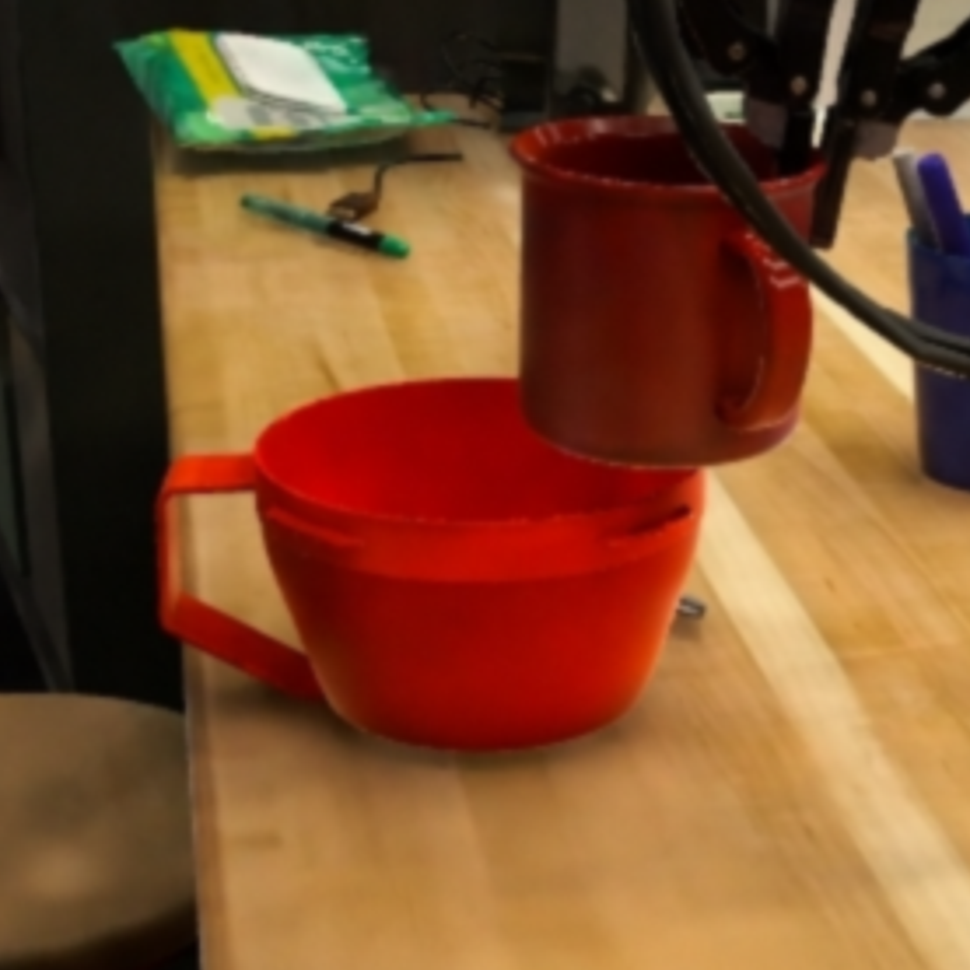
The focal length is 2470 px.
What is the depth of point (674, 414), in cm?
67.1
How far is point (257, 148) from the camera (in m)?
1.448
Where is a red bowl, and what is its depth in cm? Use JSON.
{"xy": [555, 621], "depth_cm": 70.7}
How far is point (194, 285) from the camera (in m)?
1.197
